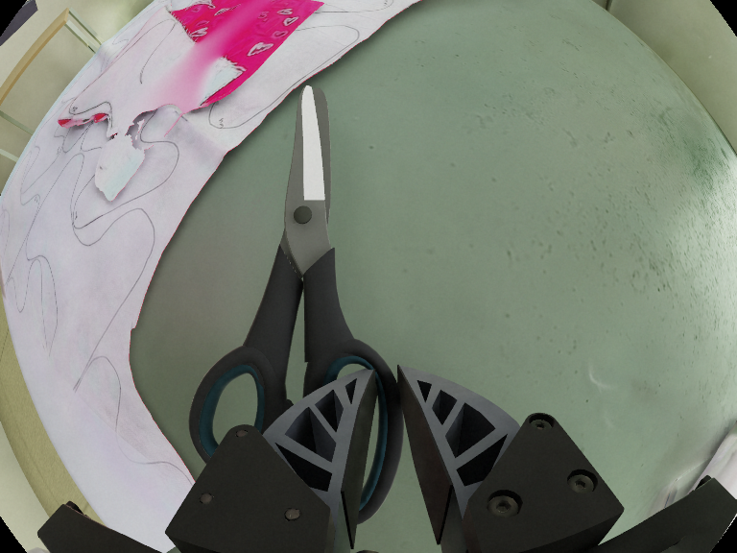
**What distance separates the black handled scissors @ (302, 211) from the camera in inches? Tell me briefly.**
In this image, the depth of the black handled scissors @ (302, 211) is roughly 5 inches.

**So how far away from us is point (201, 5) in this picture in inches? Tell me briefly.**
The camera is separated from point (201, 5) by 10 inches.

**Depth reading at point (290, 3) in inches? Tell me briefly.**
The depth of point (290, 3) is 9 inches.

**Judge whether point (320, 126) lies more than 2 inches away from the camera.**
yes

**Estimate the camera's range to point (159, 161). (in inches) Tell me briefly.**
Point (159, 161) appears at a camera distance of 8 inches.

